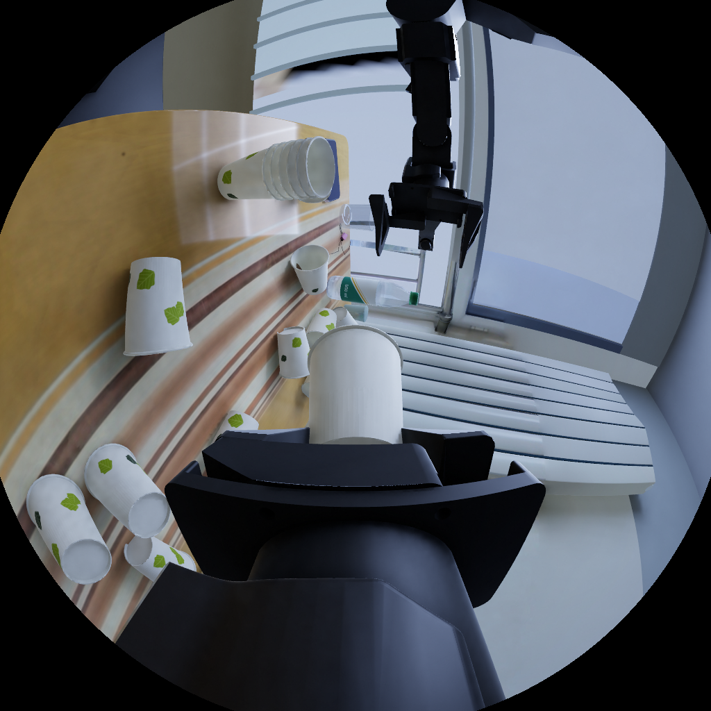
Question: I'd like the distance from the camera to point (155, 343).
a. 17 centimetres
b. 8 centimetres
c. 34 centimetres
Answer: a

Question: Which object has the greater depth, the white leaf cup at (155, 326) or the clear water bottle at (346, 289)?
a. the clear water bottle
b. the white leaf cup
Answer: a

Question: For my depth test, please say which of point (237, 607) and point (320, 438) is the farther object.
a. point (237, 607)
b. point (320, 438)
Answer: b

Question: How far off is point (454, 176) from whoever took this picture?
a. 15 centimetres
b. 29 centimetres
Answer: b

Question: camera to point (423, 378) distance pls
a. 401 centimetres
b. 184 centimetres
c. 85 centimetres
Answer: c

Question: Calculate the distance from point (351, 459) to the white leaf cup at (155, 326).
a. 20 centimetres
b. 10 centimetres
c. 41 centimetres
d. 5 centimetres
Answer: a

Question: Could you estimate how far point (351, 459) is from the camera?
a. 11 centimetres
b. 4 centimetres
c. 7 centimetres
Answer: c

